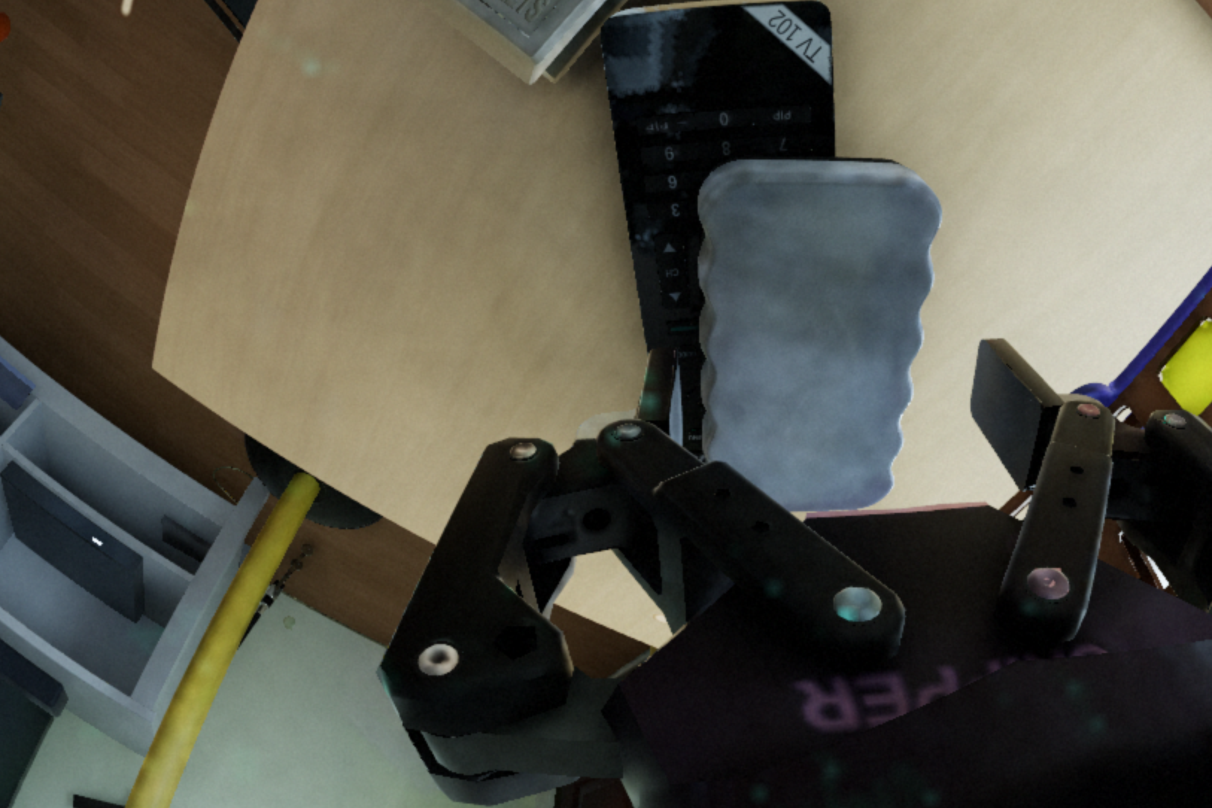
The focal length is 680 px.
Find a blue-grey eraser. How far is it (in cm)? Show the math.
Location: (816, 373)
Opposite edges: (699, 333), (924, 335)
Size in pixels = √((924 − 699)² + (335 − 333)²) = 225 px
Real size ≈ 5.7 cm
Distance = focal length × real size / size in pixels = 680 × 5.7 / 225 = 17.2 cm
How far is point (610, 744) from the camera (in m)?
0.071
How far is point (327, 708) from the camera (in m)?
1.401
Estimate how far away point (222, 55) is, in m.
0.804
